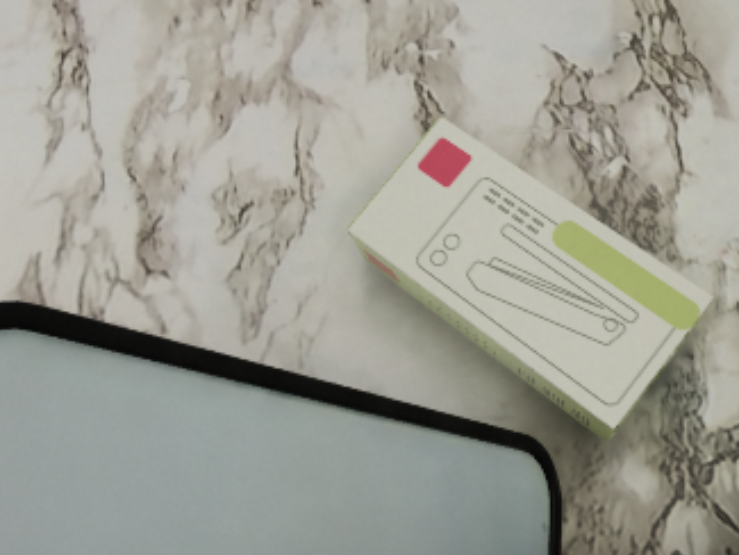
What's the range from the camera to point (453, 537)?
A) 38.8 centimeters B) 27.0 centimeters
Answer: B
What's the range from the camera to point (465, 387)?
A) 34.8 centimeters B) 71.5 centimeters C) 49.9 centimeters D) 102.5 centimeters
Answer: A
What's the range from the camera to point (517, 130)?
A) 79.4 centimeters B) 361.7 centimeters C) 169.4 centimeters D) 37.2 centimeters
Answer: D
